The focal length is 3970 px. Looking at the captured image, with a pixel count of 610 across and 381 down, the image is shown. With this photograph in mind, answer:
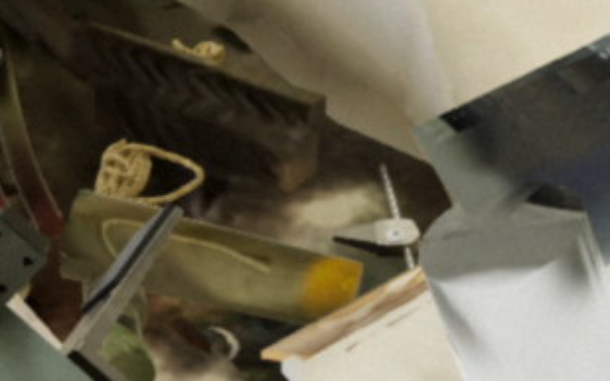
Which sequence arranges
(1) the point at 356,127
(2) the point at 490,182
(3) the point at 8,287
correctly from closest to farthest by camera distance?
1. (2) the point at 490,182
2. (3) the point at 8,287
3. (1) the point at 356,127

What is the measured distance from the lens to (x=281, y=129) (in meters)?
1.886

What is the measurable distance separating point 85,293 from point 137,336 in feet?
0.167

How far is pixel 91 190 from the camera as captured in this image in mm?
1897

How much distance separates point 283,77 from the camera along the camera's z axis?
196.1 cm

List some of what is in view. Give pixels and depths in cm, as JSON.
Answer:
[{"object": "red handled pliers", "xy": [10, 133], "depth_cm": 190.3}, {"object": "small grey fitting", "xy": [407, 241], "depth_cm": 186.3}]

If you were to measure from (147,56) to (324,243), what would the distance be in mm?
126

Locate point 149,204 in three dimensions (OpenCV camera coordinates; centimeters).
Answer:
(-7.4, 0.7, 187.7)

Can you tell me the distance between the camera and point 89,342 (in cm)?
155.9

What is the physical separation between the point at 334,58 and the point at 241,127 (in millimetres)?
104

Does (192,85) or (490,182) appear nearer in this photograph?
(490,182)

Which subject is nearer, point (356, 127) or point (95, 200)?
point (95, 200)

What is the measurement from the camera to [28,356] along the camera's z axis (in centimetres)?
153.0

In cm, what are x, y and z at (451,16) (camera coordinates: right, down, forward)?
(6.9, -8.2, 188.7)

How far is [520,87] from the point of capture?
1.304m

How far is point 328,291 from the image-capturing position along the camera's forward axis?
181.3 centimetres

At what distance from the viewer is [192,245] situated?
1.820 metres

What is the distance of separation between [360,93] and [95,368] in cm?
44.4
